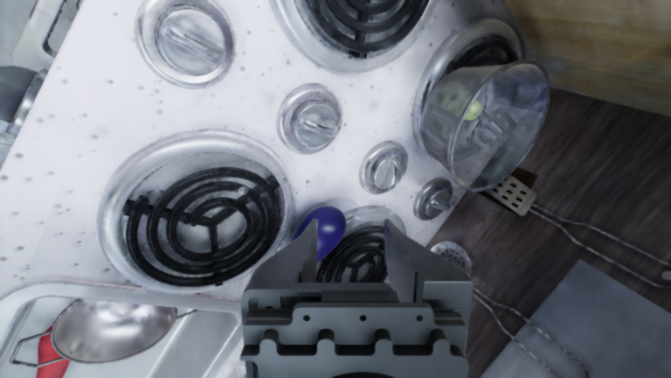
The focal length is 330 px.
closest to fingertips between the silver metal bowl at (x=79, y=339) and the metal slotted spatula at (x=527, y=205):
The metal slotted spatula.
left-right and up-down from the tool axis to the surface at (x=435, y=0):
Right: 6.3 centimetres, then up: 15.0 centimetres.
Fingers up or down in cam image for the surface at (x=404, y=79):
Up.
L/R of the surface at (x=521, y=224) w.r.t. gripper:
Right.
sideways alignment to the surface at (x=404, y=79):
Right: 4.8 centimetres.
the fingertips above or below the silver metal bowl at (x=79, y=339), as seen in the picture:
Above.
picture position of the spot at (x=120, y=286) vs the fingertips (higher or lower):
Lower.
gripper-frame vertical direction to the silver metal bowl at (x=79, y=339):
Down.
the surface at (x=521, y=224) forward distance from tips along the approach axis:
13.0 centimetres.
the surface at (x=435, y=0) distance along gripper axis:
6.9 centimetres.
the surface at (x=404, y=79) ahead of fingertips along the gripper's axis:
9.0 centimetres.
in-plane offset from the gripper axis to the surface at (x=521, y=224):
Right: 18.5 centimetres, then down: 4.5 centimetres.
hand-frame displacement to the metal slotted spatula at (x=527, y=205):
Right: 18.5 centimetres, then down: 2.3 centimetres, then forward: 12.5 centimetres.
